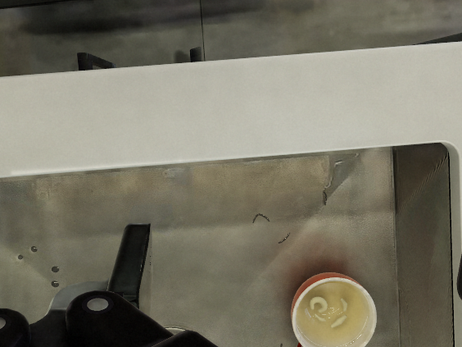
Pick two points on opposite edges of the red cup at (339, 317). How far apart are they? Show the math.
Actual span ≈ 9.2 cm
Edges: (291, 321), (376, 314)
Apparent span = √((376 - 291)² + (321 - 314)²) = 85 px
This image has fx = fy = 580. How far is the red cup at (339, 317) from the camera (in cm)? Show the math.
Distance from the camera = focal length · actual span / apparent span = 580 · 9.2 / 85 = 62.8 cm
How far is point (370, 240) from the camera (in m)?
0.683
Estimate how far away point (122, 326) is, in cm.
10.5
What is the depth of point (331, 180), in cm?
67.5
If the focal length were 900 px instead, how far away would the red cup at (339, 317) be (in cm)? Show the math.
Distance from the camera = focal length · actual span / apparent span = 900 · 9.2 / 85 = 97.4 cm
